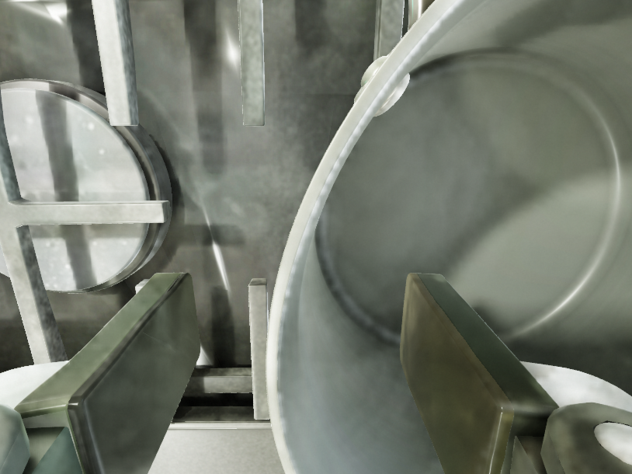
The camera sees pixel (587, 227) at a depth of 18 cm.
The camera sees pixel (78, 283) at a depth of 21 cm.
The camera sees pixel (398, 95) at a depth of 7 cm.
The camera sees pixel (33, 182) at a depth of 19 cm.
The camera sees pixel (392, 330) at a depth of 19 cm.
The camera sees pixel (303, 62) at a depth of 20 cm.
